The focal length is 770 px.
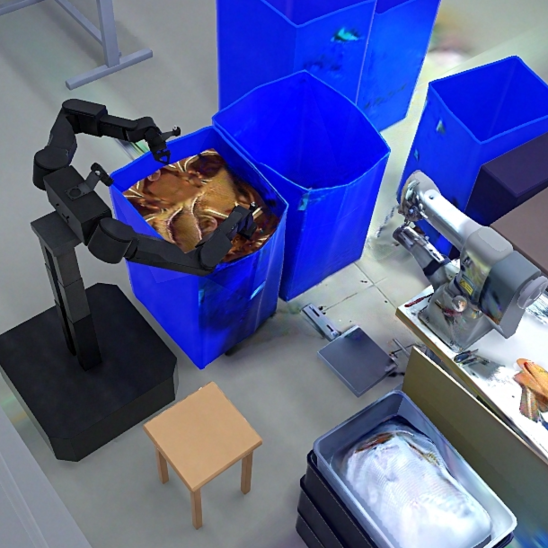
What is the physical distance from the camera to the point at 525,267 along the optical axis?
2.434m

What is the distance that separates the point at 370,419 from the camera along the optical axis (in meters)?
2.715

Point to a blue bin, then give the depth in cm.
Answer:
(193, 313), 318.2 cm

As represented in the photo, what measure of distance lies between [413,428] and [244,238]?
1.026m

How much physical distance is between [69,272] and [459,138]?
6.125 feet

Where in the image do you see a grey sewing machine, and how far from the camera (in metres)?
(506,271), 2.429 metres

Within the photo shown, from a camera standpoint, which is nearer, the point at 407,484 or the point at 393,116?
the point at 407,484

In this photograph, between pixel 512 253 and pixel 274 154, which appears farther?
pixel 274 154

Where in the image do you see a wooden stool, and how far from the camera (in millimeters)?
[209,427], 2847 millimeters

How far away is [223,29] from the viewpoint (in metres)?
4.096

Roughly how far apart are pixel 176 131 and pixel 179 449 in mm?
1202

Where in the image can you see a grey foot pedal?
[358, 371]

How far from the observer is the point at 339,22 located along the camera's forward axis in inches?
146.46

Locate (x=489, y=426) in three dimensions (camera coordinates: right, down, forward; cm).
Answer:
(72.3, 51.2, 259.6)

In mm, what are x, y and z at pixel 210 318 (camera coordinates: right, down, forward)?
(-264, 186, 3228)

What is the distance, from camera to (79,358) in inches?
125.20

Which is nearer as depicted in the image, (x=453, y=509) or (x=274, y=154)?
(x=453, y=509)

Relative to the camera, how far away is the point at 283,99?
12.264 feet

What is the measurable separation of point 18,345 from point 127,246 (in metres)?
1.035

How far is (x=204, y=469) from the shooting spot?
2.744 meters

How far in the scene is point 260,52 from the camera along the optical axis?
3924 mm
